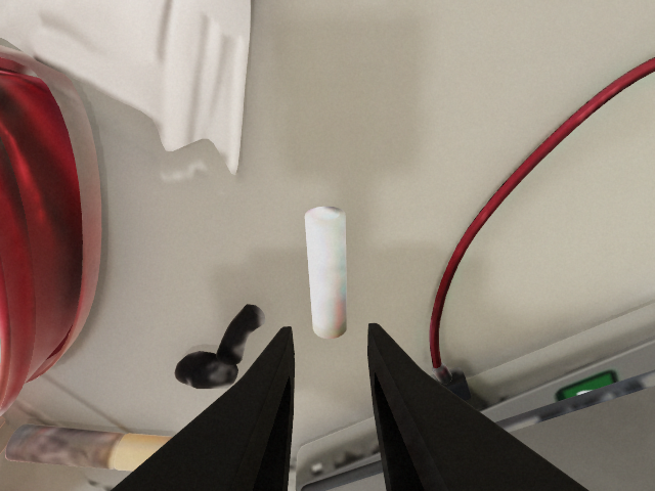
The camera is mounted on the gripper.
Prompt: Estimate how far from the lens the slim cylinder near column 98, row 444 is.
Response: It's roughly 17.4 cm from the lens.

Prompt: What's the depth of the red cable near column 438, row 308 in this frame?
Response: Roughly 14.7 cm.

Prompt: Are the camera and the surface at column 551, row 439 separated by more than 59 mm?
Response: yes

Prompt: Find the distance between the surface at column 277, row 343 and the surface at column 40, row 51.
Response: They're about 9.7 cm apart.

